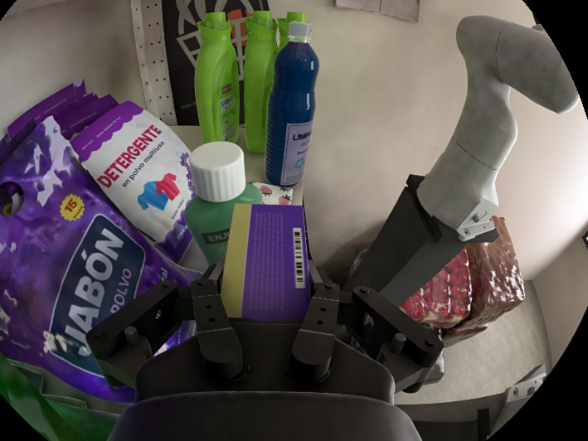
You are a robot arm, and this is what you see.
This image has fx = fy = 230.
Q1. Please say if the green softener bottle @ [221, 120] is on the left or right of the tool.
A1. Left

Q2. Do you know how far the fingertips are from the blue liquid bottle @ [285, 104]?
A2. ~243 millimeters

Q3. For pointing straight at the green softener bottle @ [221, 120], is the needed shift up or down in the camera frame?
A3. Up

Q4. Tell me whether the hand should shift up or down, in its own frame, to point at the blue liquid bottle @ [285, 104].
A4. Up

